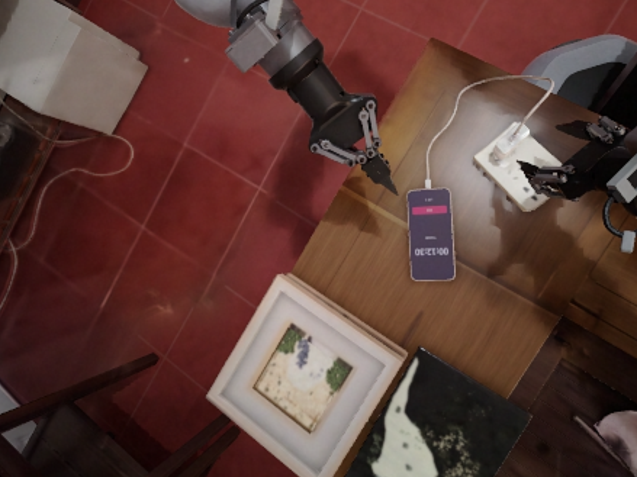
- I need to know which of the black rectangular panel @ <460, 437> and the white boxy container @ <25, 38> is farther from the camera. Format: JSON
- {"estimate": "white boxy container"}
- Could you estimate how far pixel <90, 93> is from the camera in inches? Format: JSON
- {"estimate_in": 62.2}
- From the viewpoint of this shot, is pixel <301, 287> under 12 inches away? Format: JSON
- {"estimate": false}
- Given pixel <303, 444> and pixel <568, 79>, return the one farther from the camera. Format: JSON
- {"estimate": "pixel <568, 79>"}
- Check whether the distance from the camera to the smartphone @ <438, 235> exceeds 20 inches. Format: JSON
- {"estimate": true}
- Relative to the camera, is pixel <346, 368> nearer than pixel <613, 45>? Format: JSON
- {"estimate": true}
